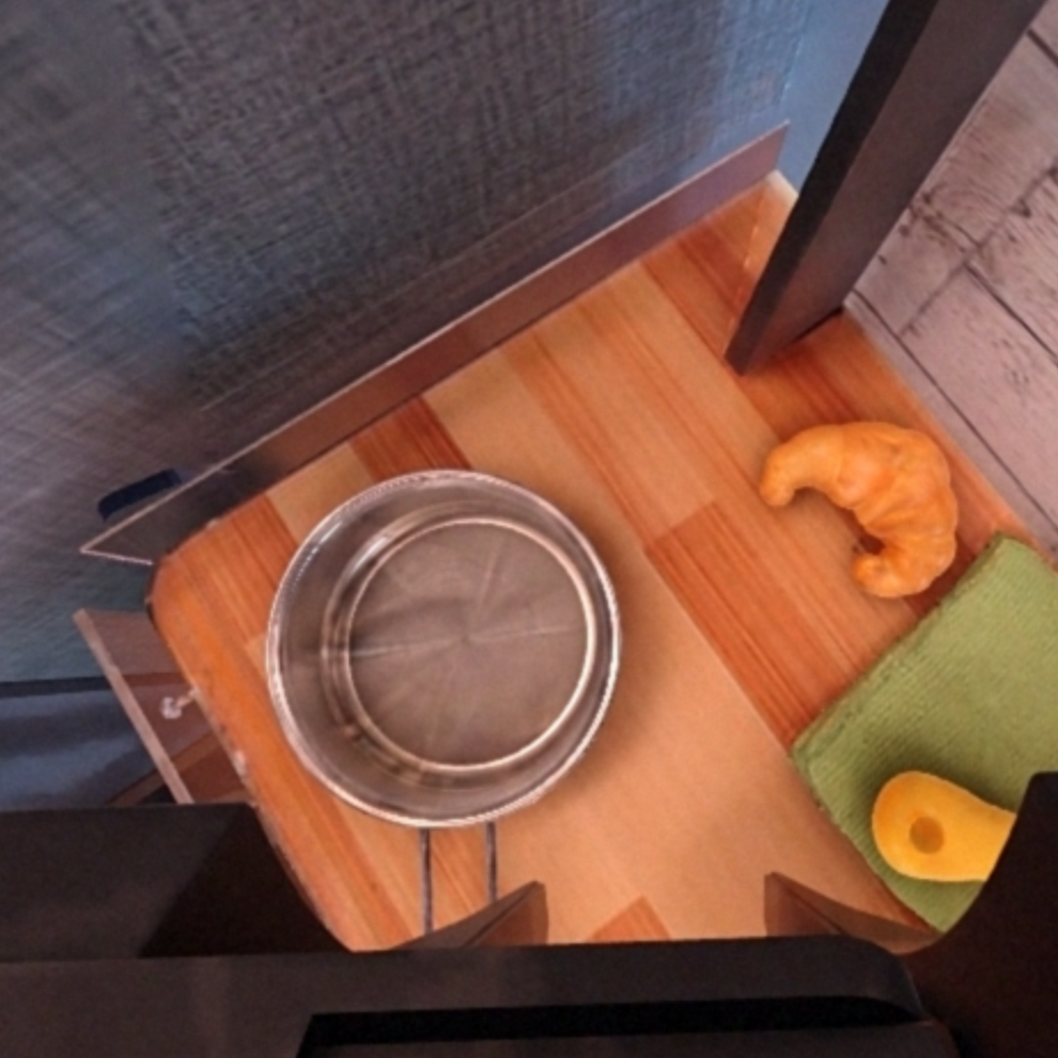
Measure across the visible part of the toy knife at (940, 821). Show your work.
Real size ~ 2.7 cm
Edge pixels: (913, 876), (958, 787)
Apparent size = sqrt((958 - 913)**2 + (876 - 787)**2) = 100 px
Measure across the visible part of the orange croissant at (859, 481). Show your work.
Real size ~ 6.0 cm
Edge pixels: (805, 431), (949, 564)
Apparent size = sqrt((949 - 805)**2 + (564 - 431)**2) = 196 px
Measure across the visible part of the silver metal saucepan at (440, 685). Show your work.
Real size ~ 9.5 cm
Edge pixels: (314, 778), (603, 567)
Apparent size = sqrt((603 - 314)**2 + (778 - 567)**2) = 358 px
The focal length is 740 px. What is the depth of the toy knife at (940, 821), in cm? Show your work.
Depth = focal length * real size / apparent size = 740 * 2.7 / 100 = 20.0 cm
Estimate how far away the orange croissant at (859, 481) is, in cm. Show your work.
Depth = focal length * real size / apparent size = 740 * 6.0 / 196 = 22.7 cm
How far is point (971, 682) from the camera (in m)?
0.229
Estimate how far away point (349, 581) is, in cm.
23.5
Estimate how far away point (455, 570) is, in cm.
23.9
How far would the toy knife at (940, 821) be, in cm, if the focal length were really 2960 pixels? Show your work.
Depth = focal length * real size / apparent size = 2960 * 2.7 / 100 = 79.9 cm
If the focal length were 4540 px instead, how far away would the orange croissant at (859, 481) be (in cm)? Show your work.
Depth = focal length * real size / apparent size = 4540 * 6.0 / 196 = 139.0 cm
